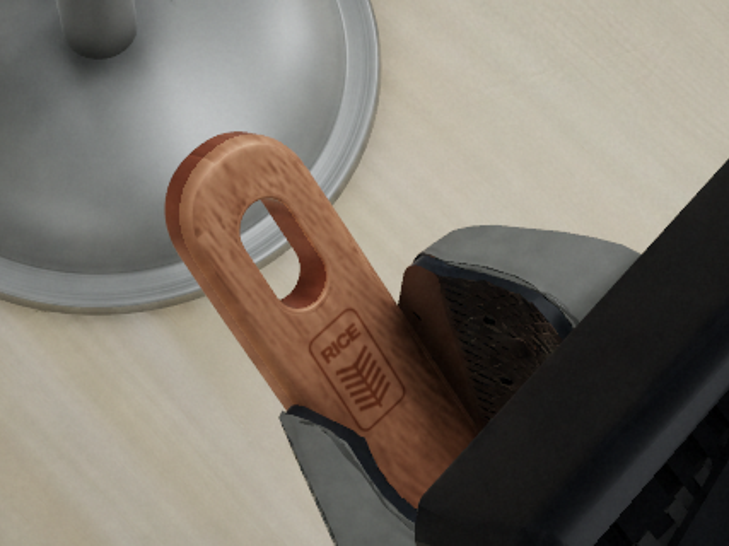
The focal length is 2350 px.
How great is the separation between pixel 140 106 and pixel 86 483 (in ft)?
0.332

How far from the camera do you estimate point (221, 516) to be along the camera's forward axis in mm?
590

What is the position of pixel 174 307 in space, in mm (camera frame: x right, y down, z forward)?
(-50, 9, 614)

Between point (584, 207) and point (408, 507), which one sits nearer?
point (408, 507)

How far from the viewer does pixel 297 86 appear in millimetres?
632

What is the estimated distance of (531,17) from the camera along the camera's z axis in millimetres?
654

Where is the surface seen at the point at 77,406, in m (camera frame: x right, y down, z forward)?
(-0.074, 0.034, 0.601)

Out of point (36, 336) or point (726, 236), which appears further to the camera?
point (36, 336)

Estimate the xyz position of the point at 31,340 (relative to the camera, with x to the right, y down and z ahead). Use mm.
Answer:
(-86, 18, 609)

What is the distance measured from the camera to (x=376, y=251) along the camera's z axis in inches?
24.49

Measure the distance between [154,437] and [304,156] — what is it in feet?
0.286

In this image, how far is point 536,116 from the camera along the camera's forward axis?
640mm

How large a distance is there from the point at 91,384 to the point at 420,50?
13.2cm

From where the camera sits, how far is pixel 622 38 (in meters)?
0.652

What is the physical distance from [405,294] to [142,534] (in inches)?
8.78

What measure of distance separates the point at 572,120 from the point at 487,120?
0.076 feet

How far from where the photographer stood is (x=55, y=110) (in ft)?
2.027

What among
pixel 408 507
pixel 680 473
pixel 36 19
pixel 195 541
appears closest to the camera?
pixel 680 473

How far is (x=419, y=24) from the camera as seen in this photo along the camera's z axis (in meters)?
0.652

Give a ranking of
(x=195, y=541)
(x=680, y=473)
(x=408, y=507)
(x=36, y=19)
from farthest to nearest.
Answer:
(x=36, y=19)
(x=195, y=541)
(x=408, y=507)
(x=680, y=473)

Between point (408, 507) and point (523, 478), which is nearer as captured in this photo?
point (523, 478)

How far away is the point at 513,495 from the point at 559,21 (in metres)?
0.431

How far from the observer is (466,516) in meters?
0.237
